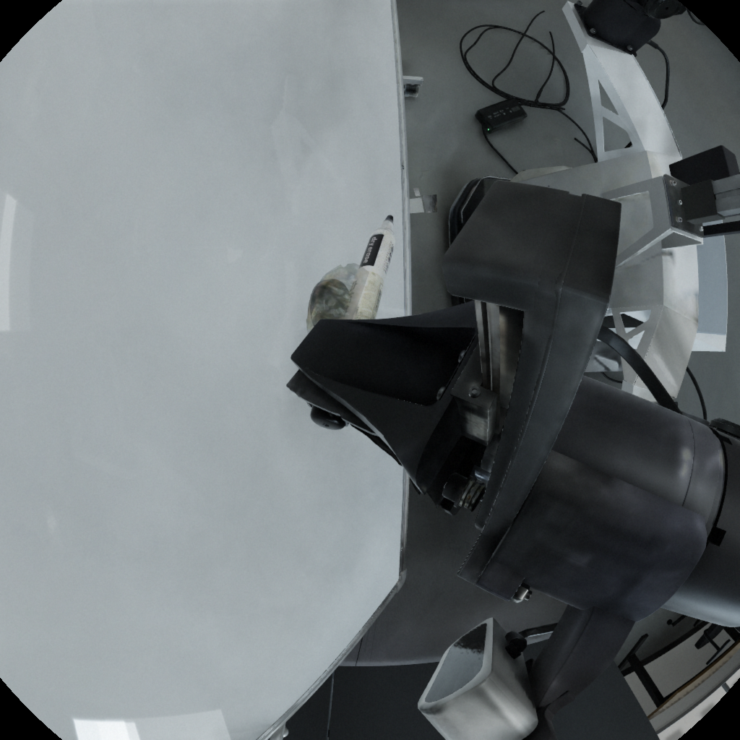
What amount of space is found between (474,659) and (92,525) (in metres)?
0.156

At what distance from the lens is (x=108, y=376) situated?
110 mm

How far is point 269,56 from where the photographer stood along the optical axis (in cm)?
14.7

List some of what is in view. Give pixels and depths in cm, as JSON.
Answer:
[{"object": "charger", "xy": [499, 112], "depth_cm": 83.4}, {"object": "whiteboard marker", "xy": [355, 284], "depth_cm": 14.6}]

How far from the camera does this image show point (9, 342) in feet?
0.226

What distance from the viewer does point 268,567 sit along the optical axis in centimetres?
19.8

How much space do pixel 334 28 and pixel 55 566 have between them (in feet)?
1.433

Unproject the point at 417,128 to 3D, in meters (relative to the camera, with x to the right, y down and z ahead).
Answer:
(0.158, -0.807, 0.896)

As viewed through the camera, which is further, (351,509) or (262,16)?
(351,509)

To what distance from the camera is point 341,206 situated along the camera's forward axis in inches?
9.51

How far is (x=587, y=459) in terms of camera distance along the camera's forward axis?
0.062 metres

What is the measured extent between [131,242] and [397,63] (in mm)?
419

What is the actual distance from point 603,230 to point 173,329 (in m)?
0.161

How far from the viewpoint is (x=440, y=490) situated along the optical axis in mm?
109

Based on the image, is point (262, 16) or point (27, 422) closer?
point (27, 422)

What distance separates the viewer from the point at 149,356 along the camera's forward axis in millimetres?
127

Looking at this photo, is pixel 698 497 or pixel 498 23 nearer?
pixel 698 497

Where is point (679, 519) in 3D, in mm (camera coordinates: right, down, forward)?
(67, 32, 44)
